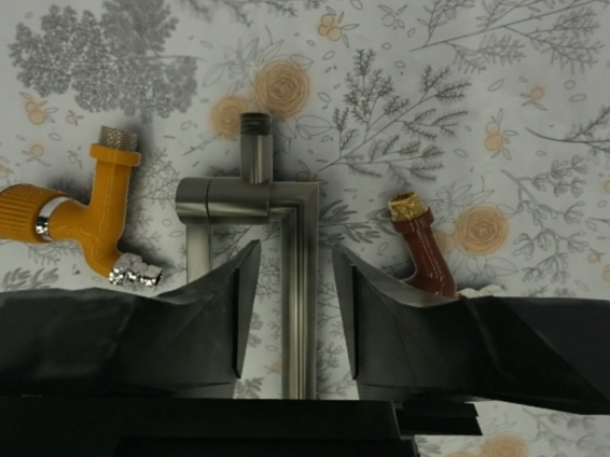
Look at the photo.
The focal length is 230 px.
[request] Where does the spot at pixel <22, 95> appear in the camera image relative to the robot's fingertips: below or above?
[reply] above
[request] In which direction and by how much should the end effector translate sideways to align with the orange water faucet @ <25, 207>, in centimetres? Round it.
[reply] 17 cm left
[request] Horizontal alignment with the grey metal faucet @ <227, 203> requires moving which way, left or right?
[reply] left
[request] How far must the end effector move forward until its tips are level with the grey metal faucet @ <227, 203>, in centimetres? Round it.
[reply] 2 cm
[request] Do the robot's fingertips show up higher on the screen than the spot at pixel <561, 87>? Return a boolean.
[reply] false
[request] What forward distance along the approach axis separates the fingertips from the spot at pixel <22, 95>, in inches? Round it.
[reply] 4 in
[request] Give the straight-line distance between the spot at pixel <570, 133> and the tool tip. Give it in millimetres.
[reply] 213 mm
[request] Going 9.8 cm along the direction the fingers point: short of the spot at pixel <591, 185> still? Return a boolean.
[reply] false
